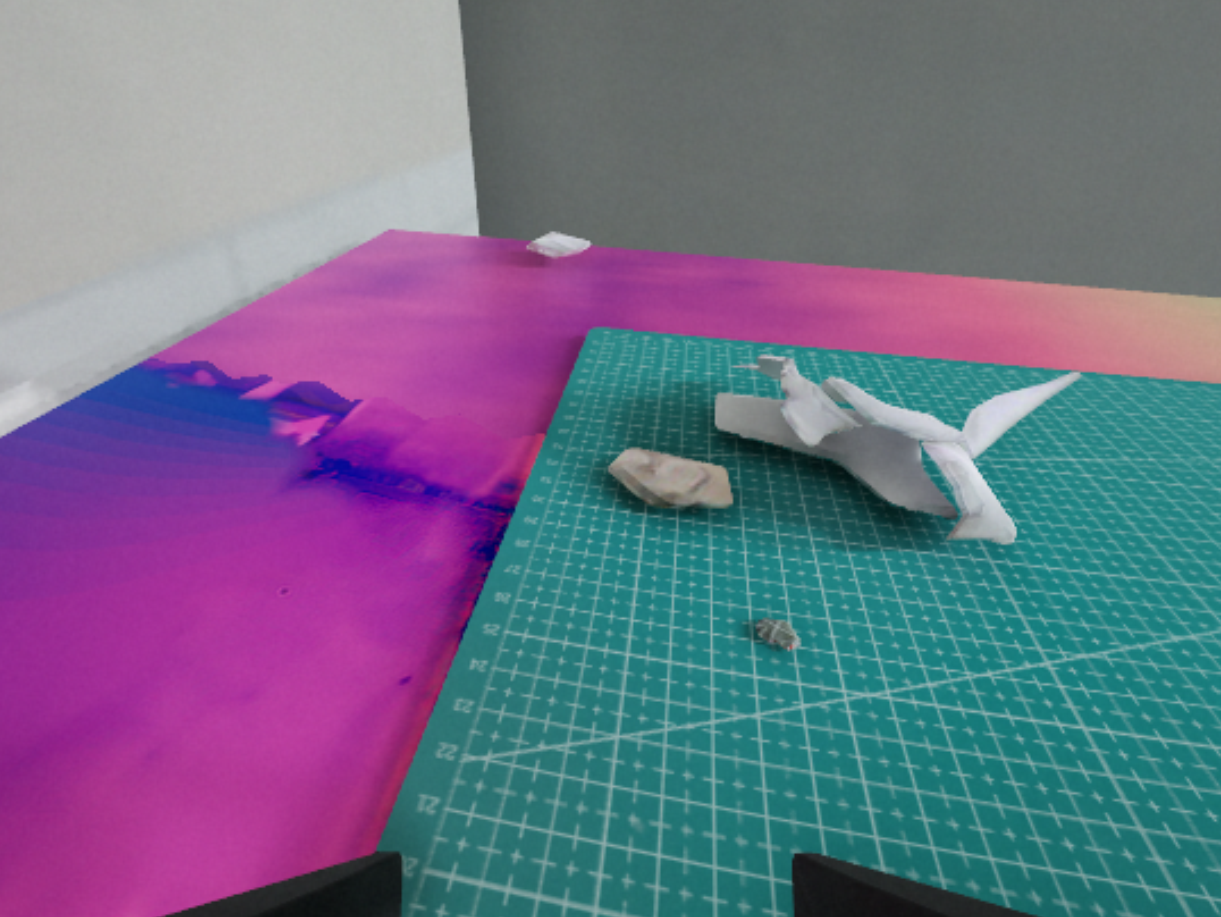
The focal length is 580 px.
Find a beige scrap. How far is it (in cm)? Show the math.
Pixel: (666, 473)
Endpoints: (608, 469), (732, 496)
Span in pixels = sqrt((732 - 608)**2 + (496 - 469)**2) = 127 px
True span ~ 4.0 cm
Depth = focal length * true span / span in pixels = 580 * 4.0 / 127 = 18.3 cm
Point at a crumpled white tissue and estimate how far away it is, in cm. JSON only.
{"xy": [815, 418], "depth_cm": 17.5}
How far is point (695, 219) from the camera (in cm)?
68.1
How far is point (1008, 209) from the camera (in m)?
0.617
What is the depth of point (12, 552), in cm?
16.9
